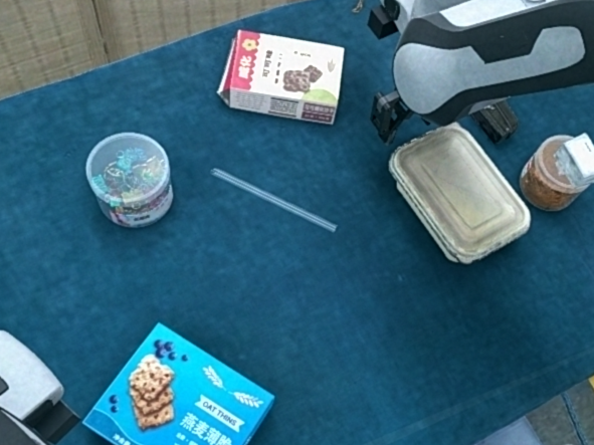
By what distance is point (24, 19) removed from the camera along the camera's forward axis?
1.513 meters

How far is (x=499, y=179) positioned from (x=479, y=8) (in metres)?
0.317

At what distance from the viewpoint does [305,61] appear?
3.091ft

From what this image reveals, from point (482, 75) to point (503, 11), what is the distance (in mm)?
92

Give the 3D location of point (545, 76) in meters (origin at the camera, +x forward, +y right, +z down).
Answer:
(0.493, 0.183, -0.106)

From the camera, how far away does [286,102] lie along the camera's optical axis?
925 millimetres

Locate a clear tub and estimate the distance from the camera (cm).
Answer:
[157, 211], 84.2 cm

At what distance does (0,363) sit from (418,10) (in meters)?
0.528

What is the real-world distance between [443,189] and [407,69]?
0.919ft

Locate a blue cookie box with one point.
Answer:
(206, 411)

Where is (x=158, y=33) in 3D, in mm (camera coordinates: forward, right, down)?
(1690, -342, -462)

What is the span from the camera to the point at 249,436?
2.327 ft

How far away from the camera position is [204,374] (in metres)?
0.730

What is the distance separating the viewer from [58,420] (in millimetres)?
457

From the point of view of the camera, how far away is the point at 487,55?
528 mm

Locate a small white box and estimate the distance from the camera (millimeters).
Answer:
(581, 155), 851 millimeters

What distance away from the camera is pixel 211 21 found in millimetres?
1692
